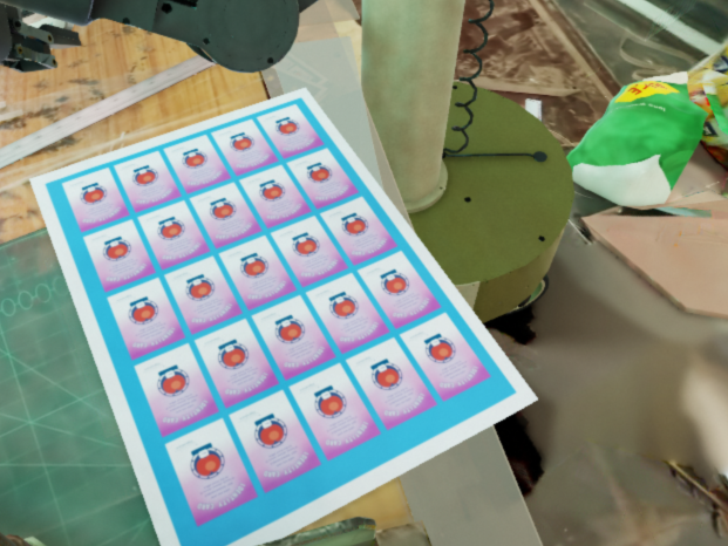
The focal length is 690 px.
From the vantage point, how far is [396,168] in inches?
48.93

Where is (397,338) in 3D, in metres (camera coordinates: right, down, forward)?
(0.032, 0.062, 0.656)

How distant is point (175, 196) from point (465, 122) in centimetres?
86.4

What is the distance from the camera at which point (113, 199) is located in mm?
750

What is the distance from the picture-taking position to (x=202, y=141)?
80.4 cm

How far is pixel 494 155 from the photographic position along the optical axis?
1404mm

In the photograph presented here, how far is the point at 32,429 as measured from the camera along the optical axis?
0.598 meters

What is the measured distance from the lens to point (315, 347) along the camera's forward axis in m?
0.648

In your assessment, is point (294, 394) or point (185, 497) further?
point (294, 394)

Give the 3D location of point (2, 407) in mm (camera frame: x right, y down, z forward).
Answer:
(-318, 118, 609)

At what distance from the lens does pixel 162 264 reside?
27.60 inches

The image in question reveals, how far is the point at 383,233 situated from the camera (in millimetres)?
728

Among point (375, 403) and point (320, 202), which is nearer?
point (375, 403)

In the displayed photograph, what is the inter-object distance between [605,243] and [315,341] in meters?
1.250

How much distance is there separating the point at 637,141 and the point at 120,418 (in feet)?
4.702

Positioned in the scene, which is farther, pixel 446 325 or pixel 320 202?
pixel 320 202

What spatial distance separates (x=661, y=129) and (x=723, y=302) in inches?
16.97

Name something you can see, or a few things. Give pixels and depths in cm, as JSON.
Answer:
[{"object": "long steel ruler", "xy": [60, 132], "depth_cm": 81.2}, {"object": "green bag", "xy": [658, 143], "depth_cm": 163.2}, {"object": "translucent rectangular sheet", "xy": [321, 74], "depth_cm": 88.0}, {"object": "flattened cardboard", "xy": [685, 259], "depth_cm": 167.4}]
